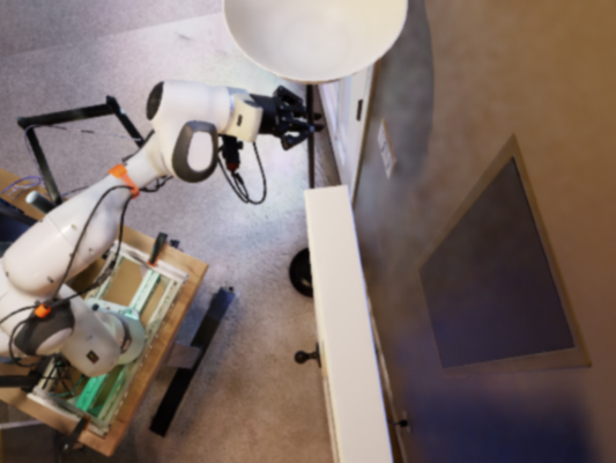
(1) Seen from the camera, which is farther off, pixel (157, 17) or the white door seen at (360, 366)?
Solution: pixel (157, 17)
(2) Who is nearer to the camera, pixel (182, 351) or pixel (606, 132)?
Solution: pixel (606, 132)
(3) Could you estimate how much farther pixel (154, 68) is from the camera than pixel (153, 442)? [metres]
Solution: ~0.44m
(4) From where this photo was taken, how far away is pixel (280, 424)? [metres]
Solution: ~2.34m
(5) In this image, is pixel (205, 71) over 2m away from the camera? Return a boolean.
Solution: true
(6) What is the direct line distance between pixel (182, 351) and the white door seen at (360, 366)? [metres]
Solution: ~1.68m
